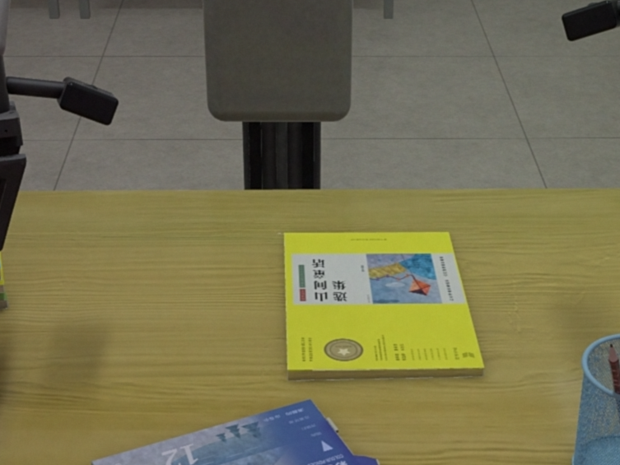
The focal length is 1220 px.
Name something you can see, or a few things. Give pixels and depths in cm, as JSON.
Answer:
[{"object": "yellow book", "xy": [411, 318], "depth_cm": 111.8}]

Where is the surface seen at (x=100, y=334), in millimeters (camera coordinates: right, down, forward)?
(-190, 93, 1113)

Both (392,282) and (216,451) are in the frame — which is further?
(392,282)

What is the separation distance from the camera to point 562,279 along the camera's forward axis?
119.6 cm

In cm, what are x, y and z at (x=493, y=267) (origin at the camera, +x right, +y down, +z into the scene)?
(18.4, 3.5, 121.6)

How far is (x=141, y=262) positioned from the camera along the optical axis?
48.19 inches

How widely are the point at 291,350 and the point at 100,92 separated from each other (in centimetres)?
28.5

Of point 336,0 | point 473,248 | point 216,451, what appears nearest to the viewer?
point 216,451

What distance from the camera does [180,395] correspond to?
1033 mm

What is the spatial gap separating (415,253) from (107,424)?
1.230 feet

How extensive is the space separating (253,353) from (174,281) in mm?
148

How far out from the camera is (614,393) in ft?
2.84

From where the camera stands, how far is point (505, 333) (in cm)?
111.3

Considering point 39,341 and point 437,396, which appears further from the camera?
point 39,341

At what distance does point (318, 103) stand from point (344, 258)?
27.3 cm

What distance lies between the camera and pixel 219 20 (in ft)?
4.50

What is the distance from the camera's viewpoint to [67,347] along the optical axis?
3.592 ft

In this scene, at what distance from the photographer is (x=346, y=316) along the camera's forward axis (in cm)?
111.9
